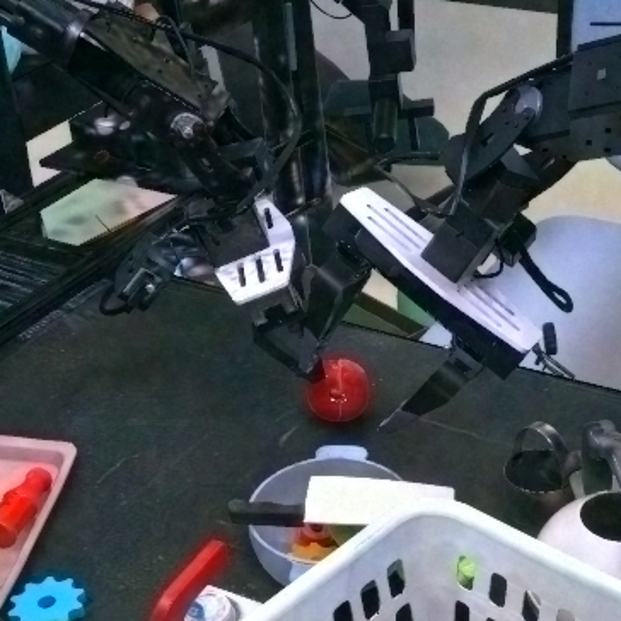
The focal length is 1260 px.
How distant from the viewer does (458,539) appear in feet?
2.551

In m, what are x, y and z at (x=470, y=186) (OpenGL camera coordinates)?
(0.094, 0.073, -0.750)

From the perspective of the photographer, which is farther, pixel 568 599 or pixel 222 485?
pixel 222 485

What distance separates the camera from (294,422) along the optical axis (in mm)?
1068

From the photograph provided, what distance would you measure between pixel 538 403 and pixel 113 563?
38.3 cm

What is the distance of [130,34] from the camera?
0.928 m

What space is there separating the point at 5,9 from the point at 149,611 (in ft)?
1.415

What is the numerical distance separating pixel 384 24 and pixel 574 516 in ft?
2.244

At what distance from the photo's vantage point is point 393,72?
137.3 centimetres

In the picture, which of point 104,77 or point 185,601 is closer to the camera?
point 185,601

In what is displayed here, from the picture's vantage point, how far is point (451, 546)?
30.82 inches

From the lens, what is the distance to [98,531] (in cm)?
96.1

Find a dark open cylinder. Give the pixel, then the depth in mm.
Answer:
(543, 461), 957 mm

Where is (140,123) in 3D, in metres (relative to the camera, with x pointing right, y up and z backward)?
(-0.121, 0.133, -0.927)

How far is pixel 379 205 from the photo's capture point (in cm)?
80.8

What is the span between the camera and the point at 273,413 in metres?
1.081

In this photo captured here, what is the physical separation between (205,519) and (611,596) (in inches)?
14.36

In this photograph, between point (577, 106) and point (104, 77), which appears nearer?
point (577, 106)
